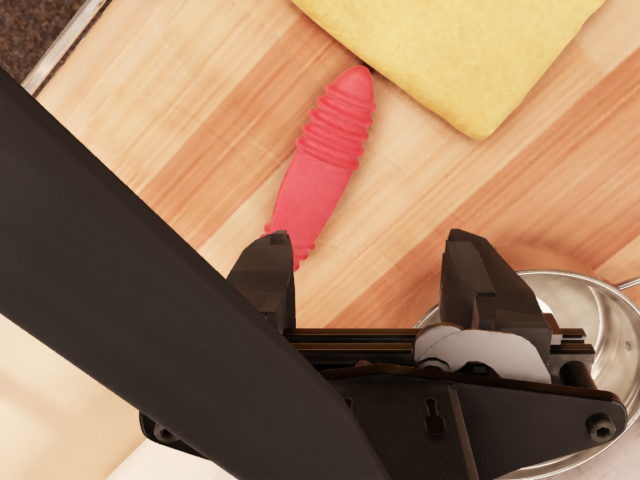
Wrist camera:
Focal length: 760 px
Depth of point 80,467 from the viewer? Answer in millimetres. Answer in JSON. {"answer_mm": 469}
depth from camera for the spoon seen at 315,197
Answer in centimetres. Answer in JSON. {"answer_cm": 26.0}
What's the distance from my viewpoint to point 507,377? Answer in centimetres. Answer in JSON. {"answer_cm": 16.4}
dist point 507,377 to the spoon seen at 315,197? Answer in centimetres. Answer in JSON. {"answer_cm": 11.4}
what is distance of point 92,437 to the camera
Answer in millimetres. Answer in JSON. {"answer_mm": 459}
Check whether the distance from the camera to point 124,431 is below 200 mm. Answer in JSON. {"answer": false}
